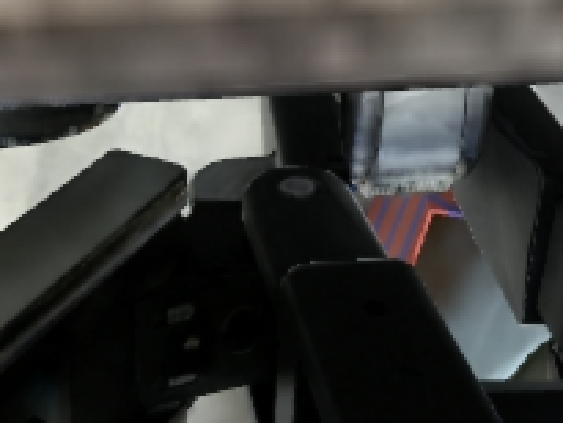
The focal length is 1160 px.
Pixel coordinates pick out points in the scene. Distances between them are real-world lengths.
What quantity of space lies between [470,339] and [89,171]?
78.6cm

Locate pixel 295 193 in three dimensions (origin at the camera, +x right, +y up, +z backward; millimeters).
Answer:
(1, 2, -125)

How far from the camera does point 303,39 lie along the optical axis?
7.4 cm

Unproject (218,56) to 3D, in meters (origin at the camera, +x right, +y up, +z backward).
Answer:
(-0.004, 0.010, -0.074)

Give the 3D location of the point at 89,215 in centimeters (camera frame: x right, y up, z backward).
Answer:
(-1.9, 0.0, -11.1)

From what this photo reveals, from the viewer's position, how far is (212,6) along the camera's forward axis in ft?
0.239

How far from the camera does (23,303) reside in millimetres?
98

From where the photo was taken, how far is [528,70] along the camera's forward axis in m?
0.076

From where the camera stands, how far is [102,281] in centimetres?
11.0

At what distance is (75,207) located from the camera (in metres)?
0.113

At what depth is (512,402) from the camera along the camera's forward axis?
10.2cm

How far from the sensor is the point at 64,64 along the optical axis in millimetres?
73

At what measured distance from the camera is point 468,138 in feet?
0.495
